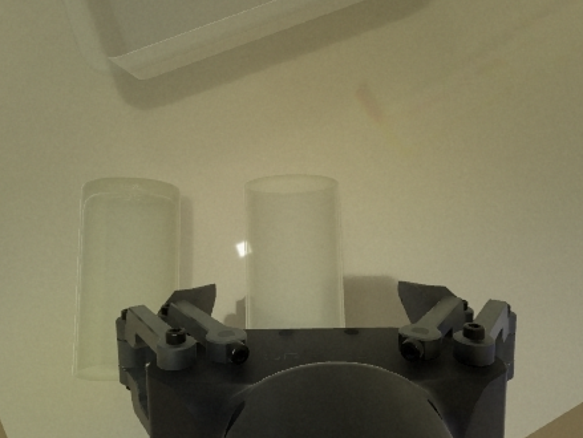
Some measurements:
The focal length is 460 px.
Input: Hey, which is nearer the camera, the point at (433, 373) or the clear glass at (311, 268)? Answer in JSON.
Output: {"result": "point at (433, 373)"}
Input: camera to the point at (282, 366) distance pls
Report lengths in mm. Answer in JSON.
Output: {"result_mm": 116}
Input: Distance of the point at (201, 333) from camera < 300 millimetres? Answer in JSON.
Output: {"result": true}
